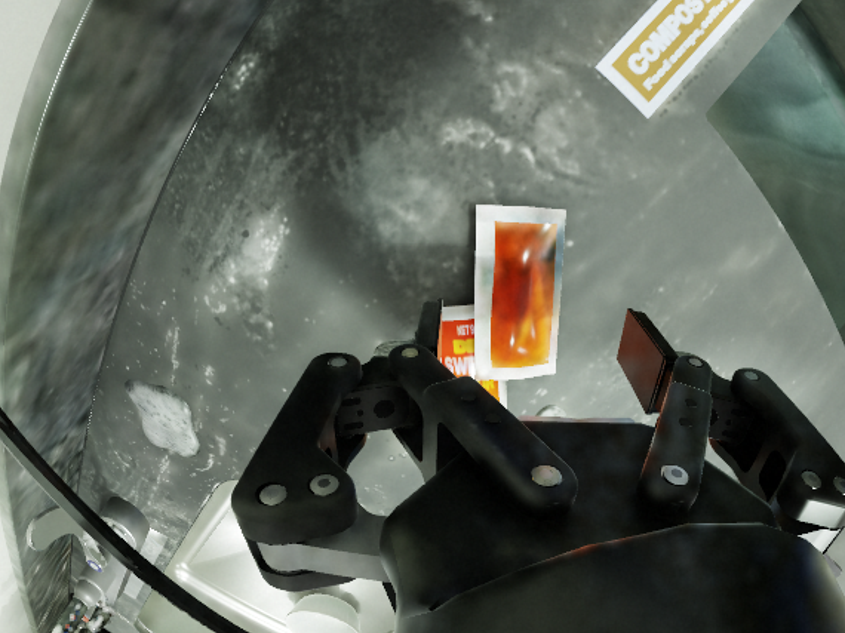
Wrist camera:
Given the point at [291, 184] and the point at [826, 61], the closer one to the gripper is the point at [291, 184].
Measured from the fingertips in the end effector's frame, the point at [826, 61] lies 26.2 centimeters right, 17.6 centimeters up and 14.8 centimeters forward.
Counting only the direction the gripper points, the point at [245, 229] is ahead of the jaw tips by 4.5 centimeters.
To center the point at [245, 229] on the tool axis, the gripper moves 13.5 centimeters left and 2.4 centimeters up.
